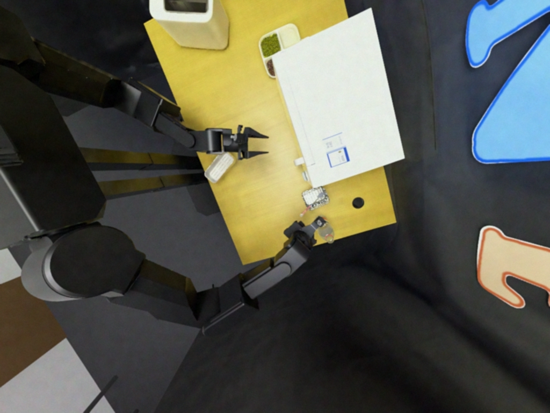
Question: Which has the lower depth value, the white rectangular tray @ 223,162 or the spot at 57,269?
Answer: the spot at 57,269

Question: Can you tell me which is farther away, the white microwave oven @ 350,64 or the spot at 74,157?
Answer: the white microwave oven @ 350,64

Question: What's the camera depth reading for the spot at 38,147? Roughly is fine.
Answer: 29 centimeters

Question: Which of the two, the spot at 36,52 or the spot at 370,123, is further from the camera?
Answer: the spot at 370,123

Question: Depth to the spot at 216,151, please. Roughly is fine.
Answer: 57 centimeters

